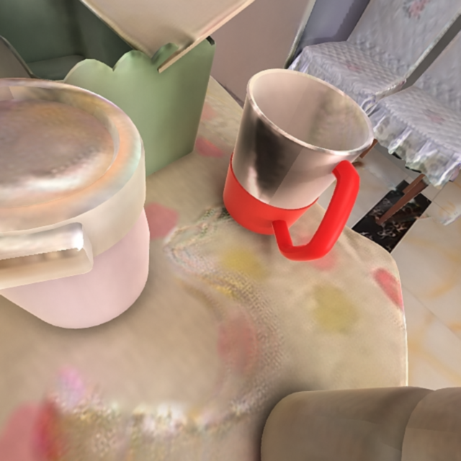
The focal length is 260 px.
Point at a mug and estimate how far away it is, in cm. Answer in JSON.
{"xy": [271, 179], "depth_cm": 14.2}
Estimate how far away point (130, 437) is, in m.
0.11
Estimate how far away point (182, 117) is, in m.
0.18
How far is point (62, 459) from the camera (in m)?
0.10
